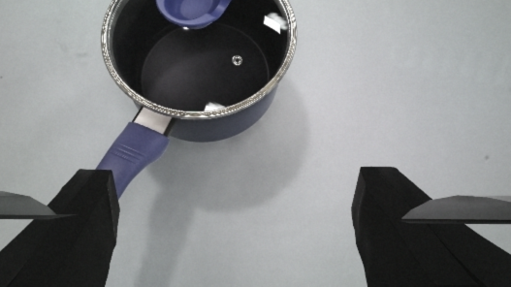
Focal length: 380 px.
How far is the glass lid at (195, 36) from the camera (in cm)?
32.0
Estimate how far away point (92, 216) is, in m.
0.109
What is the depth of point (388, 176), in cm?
12.4
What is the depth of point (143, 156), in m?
0.278
